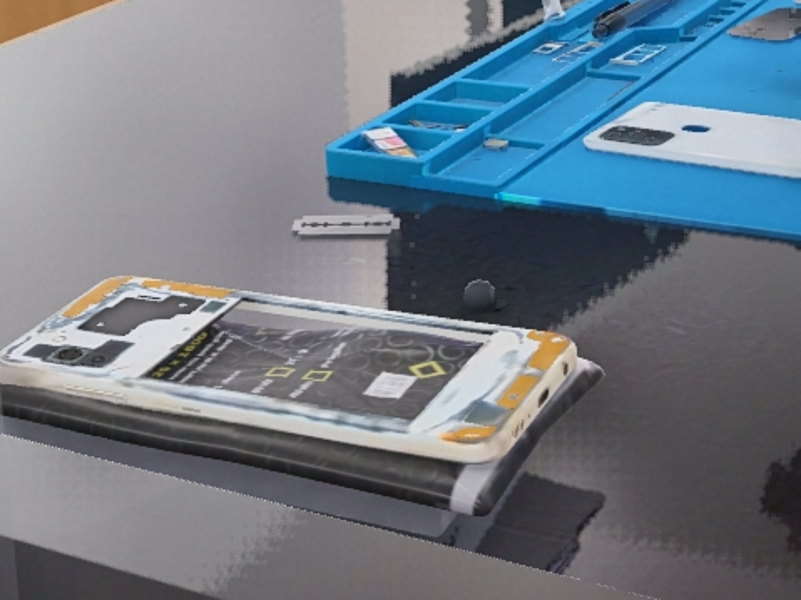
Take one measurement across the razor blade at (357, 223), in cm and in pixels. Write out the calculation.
True size: about 4.3 cm
Endpoints: (292, 225), (399, 223)
Size in the image = sqrt((399 - 292)^2 + (225 - 223)^2) = 107 px
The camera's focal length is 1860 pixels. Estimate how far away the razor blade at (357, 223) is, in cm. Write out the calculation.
Distance = focal length * true size / size in the image = 1860 * 4.3 / 107 = 74.7 cm
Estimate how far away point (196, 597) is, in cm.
39.3
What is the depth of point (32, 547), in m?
0.416
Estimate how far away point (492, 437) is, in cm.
49.0
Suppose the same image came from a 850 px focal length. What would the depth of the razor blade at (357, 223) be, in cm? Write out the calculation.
Distance = focal length * true size / size in the image = 850 * 4.3 / 107 = 34.2 cm
